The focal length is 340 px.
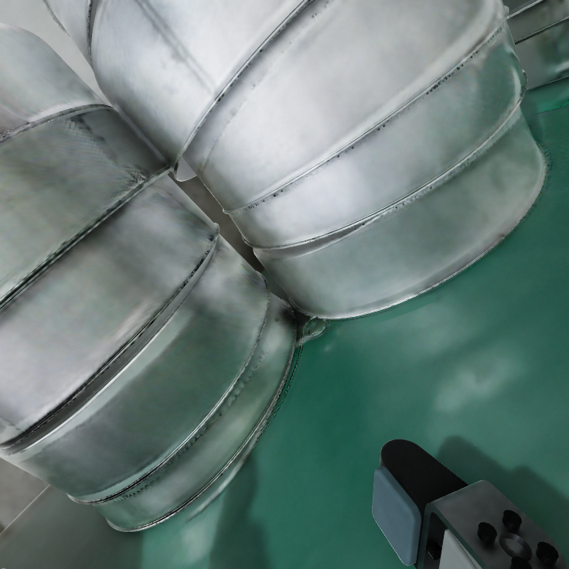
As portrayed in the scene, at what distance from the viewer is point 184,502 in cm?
23.0

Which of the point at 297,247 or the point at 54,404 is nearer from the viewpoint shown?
the point at 54,404

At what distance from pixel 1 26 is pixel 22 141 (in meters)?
0.078

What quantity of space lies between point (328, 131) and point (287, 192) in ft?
0.149

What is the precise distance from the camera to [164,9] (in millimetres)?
167

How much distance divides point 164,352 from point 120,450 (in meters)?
0.065

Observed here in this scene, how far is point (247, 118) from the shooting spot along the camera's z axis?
0.196 meters

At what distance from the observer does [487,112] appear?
19.9 centimetres

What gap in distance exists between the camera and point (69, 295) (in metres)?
0.181

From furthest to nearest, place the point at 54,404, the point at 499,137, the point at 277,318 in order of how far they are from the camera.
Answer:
the point at 277,318 > the point at 499,137 > the point at 54,404

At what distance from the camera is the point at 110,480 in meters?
0.212

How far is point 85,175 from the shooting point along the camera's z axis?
0.185 metres

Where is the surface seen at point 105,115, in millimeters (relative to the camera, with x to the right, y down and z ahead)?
(-115, -109, 217)

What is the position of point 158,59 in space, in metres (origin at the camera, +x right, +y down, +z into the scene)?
(-0.068, -0.121, 0.181)

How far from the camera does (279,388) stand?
0.838 ft

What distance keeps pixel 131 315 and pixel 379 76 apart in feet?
0.627

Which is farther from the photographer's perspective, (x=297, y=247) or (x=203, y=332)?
(x=297, y=247)
